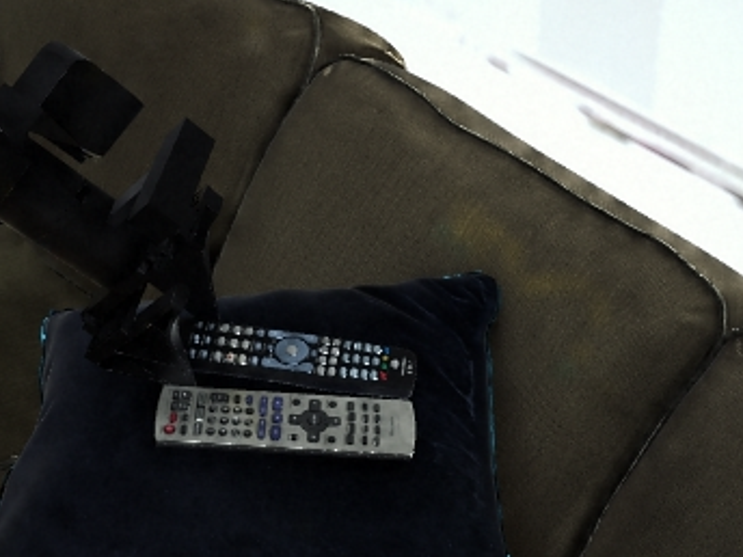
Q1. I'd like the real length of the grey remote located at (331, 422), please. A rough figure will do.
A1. 8in.

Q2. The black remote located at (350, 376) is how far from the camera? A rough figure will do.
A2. 32in.

